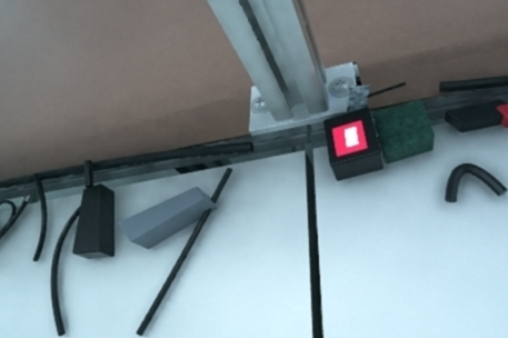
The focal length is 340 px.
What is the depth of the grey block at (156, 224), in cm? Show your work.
True size ~ 6.2 cm
Opposite edges: (127, 238), (211, 199)
Size in pixels = sqrt((211 - 127)**2 + (238 - 199)**2) = 93 px
Depth = focal length * true size / size in pixels = 340 * 6.2 / 93 = 22.7 cm
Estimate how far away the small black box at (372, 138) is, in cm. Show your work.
True size ~ 6.2 cm
Opposite edges: (328, 150), (429, 123)
Size in pixels = sqrt((429 - 328)**2 + (150 - 123)**2) = 105 px
Depth = focal length * true size / size in pixels = 340 * 6.2 / 105 = 20.1 cm
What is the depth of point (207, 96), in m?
0.29
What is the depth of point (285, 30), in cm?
17.9
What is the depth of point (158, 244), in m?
0.25
